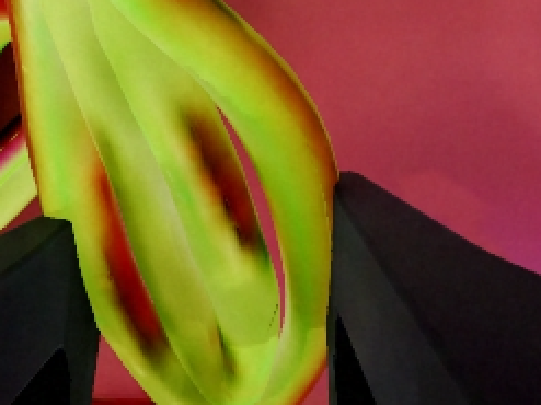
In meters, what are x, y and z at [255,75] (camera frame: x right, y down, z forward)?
(-0.001, -0.010, 0.068)

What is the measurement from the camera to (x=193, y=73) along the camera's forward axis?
0.223 ft

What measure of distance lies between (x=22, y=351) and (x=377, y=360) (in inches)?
1.07

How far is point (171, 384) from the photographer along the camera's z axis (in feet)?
0.323

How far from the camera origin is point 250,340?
89mm

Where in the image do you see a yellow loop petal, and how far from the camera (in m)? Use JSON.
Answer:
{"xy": [121, 27], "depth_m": 0.064}

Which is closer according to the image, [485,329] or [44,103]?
[485,329]

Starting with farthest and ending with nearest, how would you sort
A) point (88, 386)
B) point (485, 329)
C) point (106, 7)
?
point (88, 386)
point (106, 7)
point (485, 329)

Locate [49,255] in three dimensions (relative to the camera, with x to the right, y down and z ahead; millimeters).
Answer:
(-17, 4, 72)

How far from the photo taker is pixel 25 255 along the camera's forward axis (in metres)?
0.067

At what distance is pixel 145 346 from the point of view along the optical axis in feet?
0.309

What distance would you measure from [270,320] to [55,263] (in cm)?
2.3

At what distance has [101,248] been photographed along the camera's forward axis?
83 mm

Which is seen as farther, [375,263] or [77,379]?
[77,379]

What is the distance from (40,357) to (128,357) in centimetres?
2.5

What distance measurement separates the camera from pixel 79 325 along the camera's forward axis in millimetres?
84

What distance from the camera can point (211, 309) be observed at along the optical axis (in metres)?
0.092
